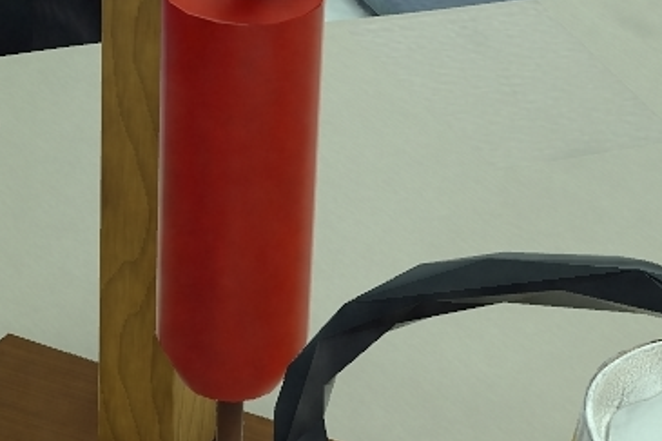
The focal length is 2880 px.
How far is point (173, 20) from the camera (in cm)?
42.6
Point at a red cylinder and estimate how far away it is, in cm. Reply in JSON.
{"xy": [209, 129], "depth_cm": 42.9}
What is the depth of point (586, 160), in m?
0.674
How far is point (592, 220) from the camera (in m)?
0.650
